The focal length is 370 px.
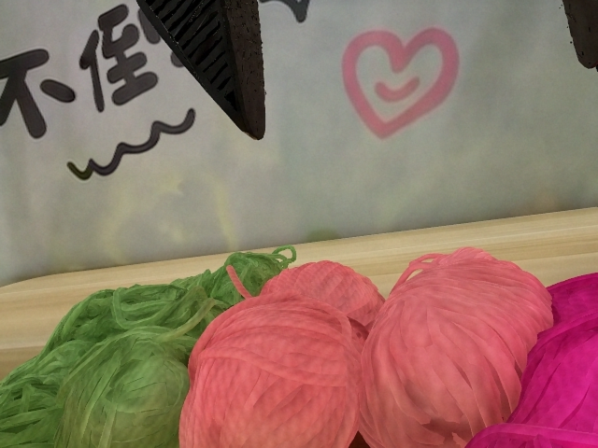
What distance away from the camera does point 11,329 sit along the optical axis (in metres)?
0.269

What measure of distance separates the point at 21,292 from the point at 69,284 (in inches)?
2.04

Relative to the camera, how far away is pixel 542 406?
62mm

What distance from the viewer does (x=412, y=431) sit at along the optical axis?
74mm

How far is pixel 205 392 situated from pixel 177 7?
0.097m

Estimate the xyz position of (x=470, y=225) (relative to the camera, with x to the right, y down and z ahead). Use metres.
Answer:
(0.194, 0.002, 0.415)

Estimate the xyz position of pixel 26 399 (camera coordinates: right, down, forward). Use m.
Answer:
(-0.082, 0.053, 0.110)

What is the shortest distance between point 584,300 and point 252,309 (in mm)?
76

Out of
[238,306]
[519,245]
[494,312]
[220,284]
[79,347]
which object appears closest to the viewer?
[494,312]

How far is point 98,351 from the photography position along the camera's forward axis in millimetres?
106

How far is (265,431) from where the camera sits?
0.249ft

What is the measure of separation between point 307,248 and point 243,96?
33.6 cm

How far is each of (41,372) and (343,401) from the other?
0.111m

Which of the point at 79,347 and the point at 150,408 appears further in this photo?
the point at 79,347

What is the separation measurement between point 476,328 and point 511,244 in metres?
0.262

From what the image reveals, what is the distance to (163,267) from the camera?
0.444 meters

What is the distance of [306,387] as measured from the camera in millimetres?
80

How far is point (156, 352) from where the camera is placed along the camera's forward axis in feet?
0.335

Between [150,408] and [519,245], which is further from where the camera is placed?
[519,245]

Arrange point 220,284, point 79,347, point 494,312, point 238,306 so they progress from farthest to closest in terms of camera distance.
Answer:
point 220,284, point 79,347, point 238,306, point 494,312

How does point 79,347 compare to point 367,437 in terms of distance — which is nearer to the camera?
point 367,437

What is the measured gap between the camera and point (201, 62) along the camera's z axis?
0.094m

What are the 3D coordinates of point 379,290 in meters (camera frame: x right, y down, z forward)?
(0.051, 0.042, 0.230)
